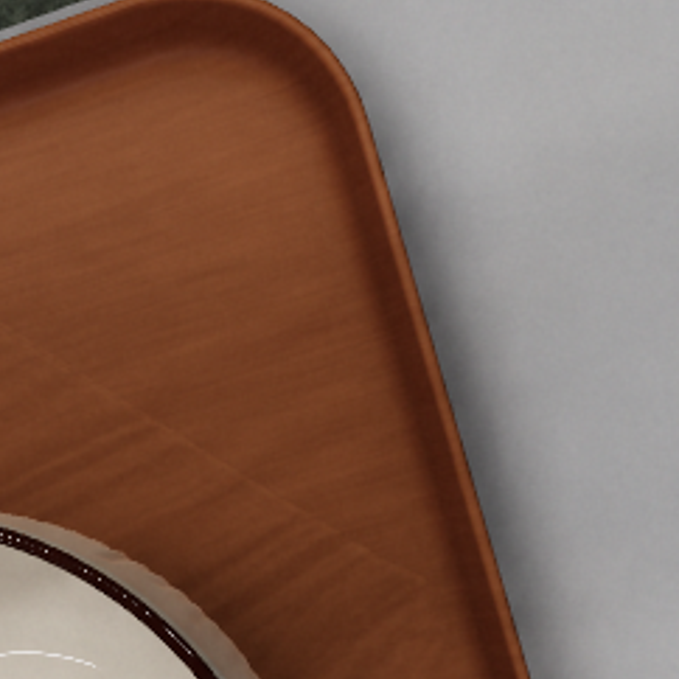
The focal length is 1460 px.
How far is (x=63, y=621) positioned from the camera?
248mm

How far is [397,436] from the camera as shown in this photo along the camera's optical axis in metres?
0.254

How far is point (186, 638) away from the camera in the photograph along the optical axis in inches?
7.63

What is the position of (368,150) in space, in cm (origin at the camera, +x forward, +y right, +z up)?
(24.5, 0.5, 3.1)

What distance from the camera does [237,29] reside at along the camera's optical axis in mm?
254

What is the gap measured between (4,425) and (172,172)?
5.5 centimetres

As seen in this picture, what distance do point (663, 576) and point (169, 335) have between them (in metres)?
0.096

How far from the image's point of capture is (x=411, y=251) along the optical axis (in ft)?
0.850

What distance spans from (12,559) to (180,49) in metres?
0.094

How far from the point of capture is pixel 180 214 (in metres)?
0.260

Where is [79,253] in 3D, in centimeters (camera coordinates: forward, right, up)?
(26.3, -4.7, 1.5)

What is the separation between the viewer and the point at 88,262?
26.2cm

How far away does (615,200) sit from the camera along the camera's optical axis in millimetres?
254

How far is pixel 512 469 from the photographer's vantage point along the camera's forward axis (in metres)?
0.256

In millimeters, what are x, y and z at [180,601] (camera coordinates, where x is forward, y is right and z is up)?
(209, -23, -38)

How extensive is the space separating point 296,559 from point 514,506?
0.040m
